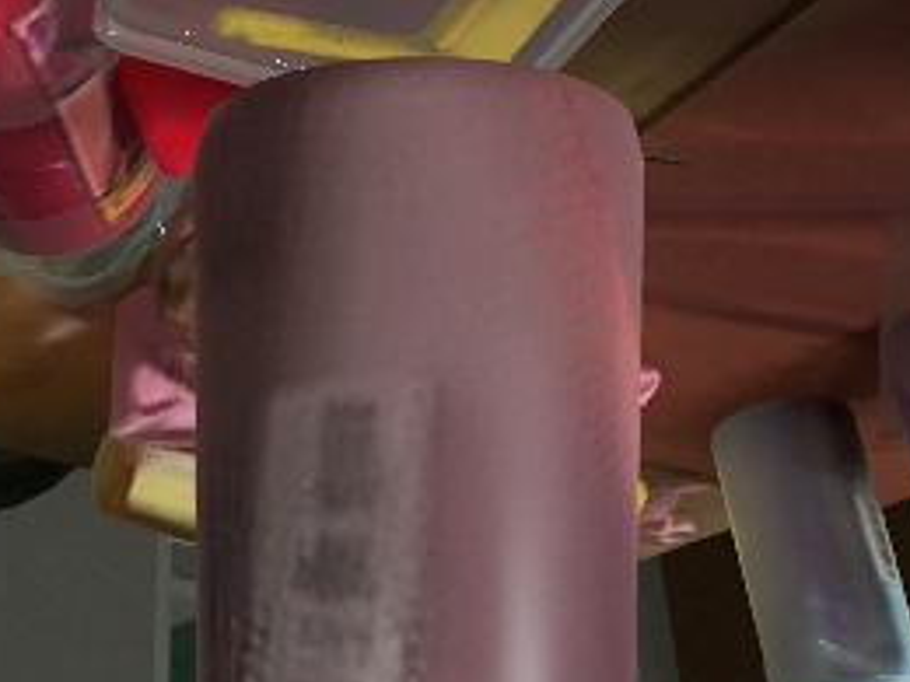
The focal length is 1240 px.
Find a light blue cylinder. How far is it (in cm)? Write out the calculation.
Position in the image: (824, 641)
Opposite edges: (756, 626), (899, 581)
Size in the image = √((899 − 756)² + (626 − 581)²) = 150 px
Physical size ≈ 5.0 cm
Distance = focal length × physical size ÷ size in the image = 1240 × 5.0 ÷ 150 = 41.3 cm
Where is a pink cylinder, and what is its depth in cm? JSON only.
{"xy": [376, 641], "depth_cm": 12.3}
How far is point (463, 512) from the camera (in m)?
0.12
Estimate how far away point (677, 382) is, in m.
0.44
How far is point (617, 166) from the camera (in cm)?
13.7
